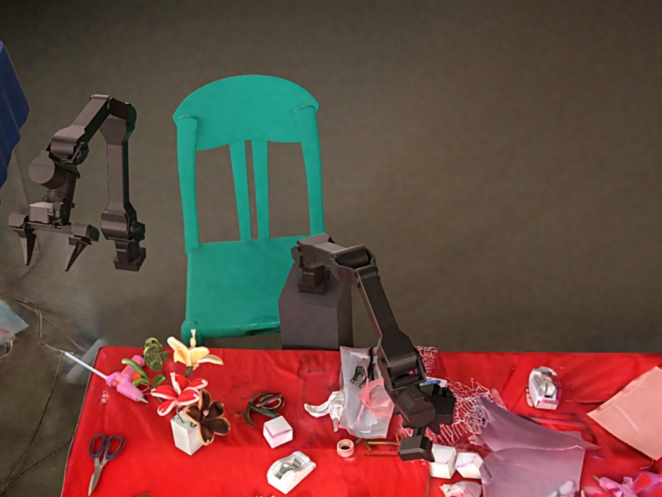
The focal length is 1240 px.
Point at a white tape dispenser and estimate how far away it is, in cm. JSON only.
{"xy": [287, 476], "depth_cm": 260.1}
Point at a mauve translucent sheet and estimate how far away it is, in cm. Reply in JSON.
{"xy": [526, 471], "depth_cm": 259.6}
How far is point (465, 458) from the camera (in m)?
2.59
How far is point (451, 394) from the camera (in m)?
2.51
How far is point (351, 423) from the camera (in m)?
2.73
